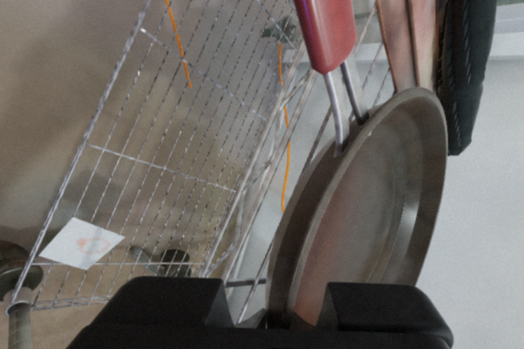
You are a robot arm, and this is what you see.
How far do I need to slide sideways to line up with the flat brown slab seen at (424, 7)? 12.7 cm right, roughly.
sideways move needed to align with the black furled folding umbrella seen at (471, 53)? Should be 18.9 cm right.
Would the hand remain short of the flat brown slab seen at (424, 7) following a 9 cm forward move along its axis? yes
